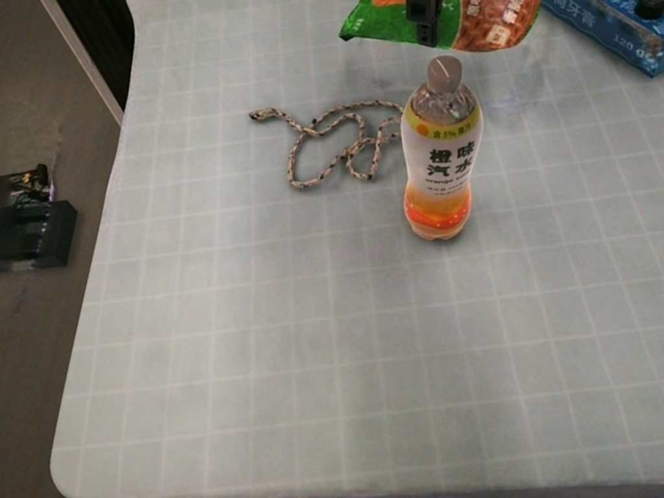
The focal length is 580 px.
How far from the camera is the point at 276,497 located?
48.6 cm

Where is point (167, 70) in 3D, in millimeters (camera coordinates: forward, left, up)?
(764, 218, 237)

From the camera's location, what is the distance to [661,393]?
19.14 inches

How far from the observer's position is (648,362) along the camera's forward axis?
1.650ft

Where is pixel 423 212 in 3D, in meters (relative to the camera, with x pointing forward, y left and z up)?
(0.546, -0.087, 0.035)

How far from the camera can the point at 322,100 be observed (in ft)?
2.304

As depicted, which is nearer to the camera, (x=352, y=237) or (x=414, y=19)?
(x=414, y=19)

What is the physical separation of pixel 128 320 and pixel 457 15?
1.481 feet

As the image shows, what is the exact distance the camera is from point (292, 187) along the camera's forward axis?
0.643 meters

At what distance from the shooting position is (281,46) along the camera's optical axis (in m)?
0.760

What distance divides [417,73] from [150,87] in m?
0.346

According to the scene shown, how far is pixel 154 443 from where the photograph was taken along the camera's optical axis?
51.9cm

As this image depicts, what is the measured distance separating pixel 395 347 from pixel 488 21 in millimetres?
333

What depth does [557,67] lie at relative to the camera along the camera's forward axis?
684 mm

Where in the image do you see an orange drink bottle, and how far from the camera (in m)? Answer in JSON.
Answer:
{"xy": [432, 145], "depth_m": 0.457}

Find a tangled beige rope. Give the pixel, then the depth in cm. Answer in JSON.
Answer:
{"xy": [309, 130], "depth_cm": 66.6}

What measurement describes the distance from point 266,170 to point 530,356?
1.131 feet

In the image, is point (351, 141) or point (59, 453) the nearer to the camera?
point (59, 453)

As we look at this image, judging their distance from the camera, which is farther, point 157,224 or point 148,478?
point 157,224
